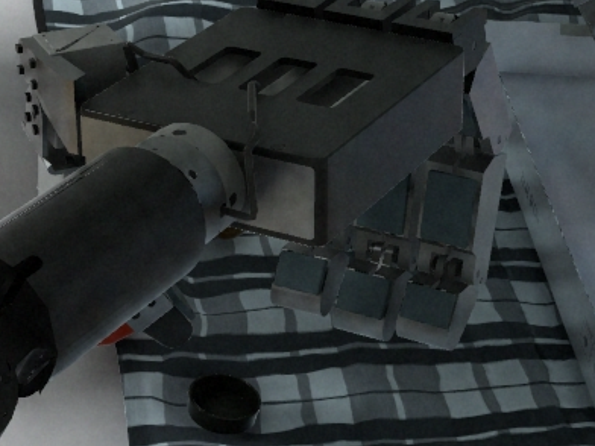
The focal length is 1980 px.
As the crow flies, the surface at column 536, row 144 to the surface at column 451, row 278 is 10.0 inches.
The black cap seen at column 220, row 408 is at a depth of 35.1 inches.
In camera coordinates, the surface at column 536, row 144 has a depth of 42.7 inches.
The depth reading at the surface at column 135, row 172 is 25.5 inches.
